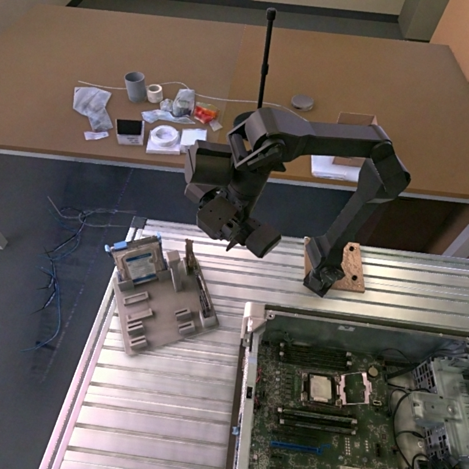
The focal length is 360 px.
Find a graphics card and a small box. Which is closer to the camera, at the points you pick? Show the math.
Graphics card: at (192, 263), depth ≈ 91.0 cm
Small box: at (133, 128), depth ≈ 137.1 cm
Compare the depths: 91.0 < 137.1
Closer to the camera: graphics card
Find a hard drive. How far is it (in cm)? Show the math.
Pixel: (129, 263)
Edge pixels: (116, 266), (162, 254)
Apparent size = √((162 - 116)² + (266 - 254)²) = 48 px
Real size ≈ 10.8 cm
Depth = focal length · real size / apparent size = 360 · 10.8 / 48 = 81.0 cm
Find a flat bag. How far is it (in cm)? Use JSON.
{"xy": [152, 116], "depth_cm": 147.3}
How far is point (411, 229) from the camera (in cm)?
177.6
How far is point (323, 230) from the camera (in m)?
2.142
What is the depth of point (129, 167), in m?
2.389
